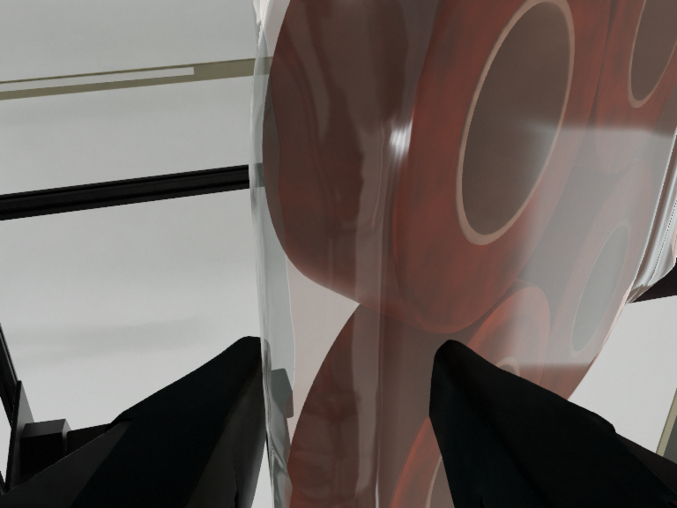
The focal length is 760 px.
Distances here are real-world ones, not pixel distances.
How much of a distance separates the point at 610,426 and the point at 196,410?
0.042 metres

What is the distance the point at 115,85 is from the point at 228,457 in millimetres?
905

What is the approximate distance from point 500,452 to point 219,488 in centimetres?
2.8

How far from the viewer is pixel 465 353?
0.324 feet

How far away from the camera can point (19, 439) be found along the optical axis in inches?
32.83

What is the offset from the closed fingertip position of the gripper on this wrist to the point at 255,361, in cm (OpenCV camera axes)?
(-1.2, -0.1, -0.4)

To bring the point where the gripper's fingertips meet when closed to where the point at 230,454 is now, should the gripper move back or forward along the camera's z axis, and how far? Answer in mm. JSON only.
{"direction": "back", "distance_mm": 21}

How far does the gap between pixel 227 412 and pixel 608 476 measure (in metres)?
0.038

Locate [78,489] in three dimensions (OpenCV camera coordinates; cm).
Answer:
(-2.2, 2.0, 6.3)

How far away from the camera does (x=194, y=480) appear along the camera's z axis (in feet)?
0.213

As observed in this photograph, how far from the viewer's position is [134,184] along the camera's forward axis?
2.600 feet

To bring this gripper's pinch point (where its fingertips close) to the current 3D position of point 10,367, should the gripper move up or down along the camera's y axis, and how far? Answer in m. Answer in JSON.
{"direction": "down", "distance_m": 0.114}

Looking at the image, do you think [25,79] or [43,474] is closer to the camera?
[43,474]

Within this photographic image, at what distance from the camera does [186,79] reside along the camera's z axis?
3.077ft

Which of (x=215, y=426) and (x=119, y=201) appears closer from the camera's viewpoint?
(x=215, y=426)

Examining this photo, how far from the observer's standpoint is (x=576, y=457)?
0.069m

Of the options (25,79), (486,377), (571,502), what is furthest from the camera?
(25,79)

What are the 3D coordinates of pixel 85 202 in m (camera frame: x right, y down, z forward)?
(-0.261, -0.053, 0.789)

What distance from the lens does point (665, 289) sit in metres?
1.148

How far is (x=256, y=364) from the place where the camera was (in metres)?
0.097

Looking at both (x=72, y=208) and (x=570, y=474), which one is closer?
(x=570, y=474)

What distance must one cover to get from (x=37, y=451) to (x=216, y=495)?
2.758 ft

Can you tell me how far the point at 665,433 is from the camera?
1615 mm

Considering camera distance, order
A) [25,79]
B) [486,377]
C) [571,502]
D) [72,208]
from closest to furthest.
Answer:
[571,502], [486,377], [72,208], [25,79]

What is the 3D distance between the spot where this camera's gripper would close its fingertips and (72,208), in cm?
73.7

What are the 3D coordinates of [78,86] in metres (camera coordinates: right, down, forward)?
(-0.309, -0.198, 0.908)

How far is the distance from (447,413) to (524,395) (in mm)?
15
